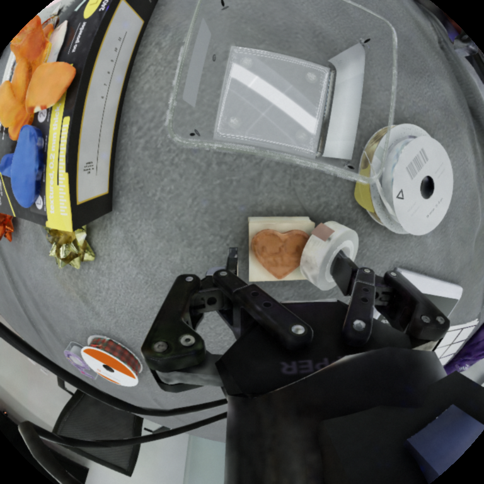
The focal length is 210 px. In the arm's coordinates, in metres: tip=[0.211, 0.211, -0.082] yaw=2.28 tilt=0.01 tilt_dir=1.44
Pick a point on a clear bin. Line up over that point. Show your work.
Clear bin: pixel (249, 69)
Spot straight below the gripper: (281, 247)
Offset right in the picture ≈ -0.027 m
Offset up in the picture ≈ 0.146 m
Picture right, in the arm's axes = (cos(yaw), sin(yaw)) = (cos(2.28), sin(2.28)) = (-0.651, 0.759)
Picture up, in the arm's axes = (-sin(yaw), cos(yaw)) = (-0.759, -0.651)
Move = offset right × picture right + offset up × picture up = -0.027 × (-0.651, 0.759) + 0.146 × (-0.759, -0.651) = (-0.093, -0.116) m
Goal = tip + move = (0.211, 0.211) + (-0.093, -0.116) = (0.118, 0.095) m
Length of the move = √((-0.093)² + (-0.116)²) = 0.149 m
Lined up before moving (within 0.02 m)? 0.149 ≥ 0.02, so no
